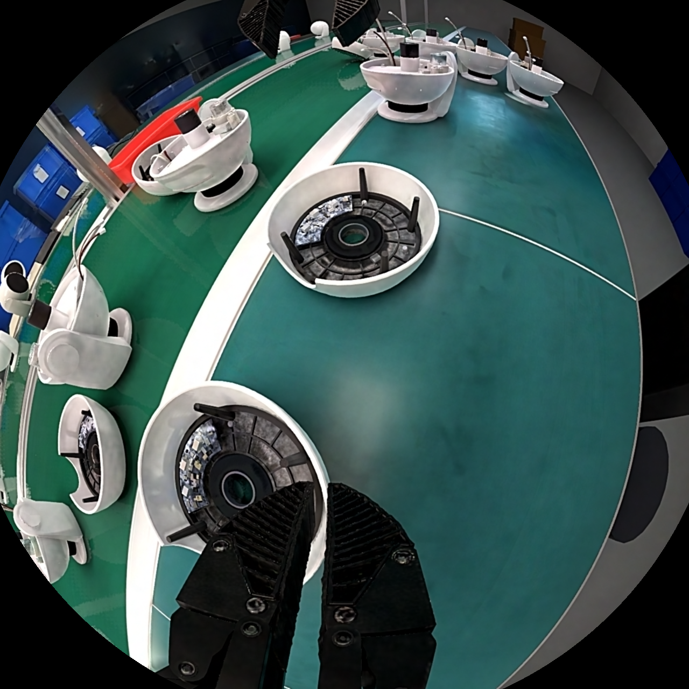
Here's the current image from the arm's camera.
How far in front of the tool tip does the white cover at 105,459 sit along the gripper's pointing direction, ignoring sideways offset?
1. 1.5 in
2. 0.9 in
1. 1.5 in

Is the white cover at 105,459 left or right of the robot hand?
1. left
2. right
1. left

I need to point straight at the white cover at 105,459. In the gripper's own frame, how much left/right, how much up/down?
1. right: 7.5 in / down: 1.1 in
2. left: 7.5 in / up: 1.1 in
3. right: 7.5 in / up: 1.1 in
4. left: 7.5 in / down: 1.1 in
4. left: 7.5 in / down: 1.1 in

